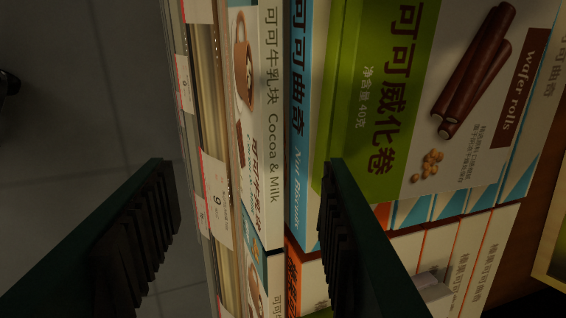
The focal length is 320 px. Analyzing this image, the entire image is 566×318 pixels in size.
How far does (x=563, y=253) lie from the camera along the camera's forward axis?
34.6 centimetres

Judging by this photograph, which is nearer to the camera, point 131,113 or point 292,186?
point 292,186

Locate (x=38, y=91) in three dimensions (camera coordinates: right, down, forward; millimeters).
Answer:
(-959, -265, 1256)

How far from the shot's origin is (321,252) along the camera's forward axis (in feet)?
0.31

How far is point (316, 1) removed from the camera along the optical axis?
0.12 meters

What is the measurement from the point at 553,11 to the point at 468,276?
0.607 feet

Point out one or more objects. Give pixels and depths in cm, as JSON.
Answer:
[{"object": "shelf price rail", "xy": [207, 126], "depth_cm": 24.2}, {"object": "biscuit box", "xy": [490, 259], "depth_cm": 24.2}]

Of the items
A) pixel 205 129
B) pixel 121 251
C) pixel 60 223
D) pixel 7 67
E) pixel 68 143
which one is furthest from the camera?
pixel 60 223

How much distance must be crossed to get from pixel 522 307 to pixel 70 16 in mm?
1532

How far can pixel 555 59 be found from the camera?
18.1 cm

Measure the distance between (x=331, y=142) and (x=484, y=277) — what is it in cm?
20.4

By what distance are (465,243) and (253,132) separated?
0.17 meters

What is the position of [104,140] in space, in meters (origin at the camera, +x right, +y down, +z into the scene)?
(-0.787, -0.080, 1.409)

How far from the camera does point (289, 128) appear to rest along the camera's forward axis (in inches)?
6.58

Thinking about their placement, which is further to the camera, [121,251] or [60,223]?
[60,223]

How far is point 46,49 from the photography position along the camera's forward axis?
3.977 feet

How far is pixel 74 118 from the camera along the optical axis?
4.380ft

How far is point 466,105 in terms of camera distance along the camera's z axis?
143 mm
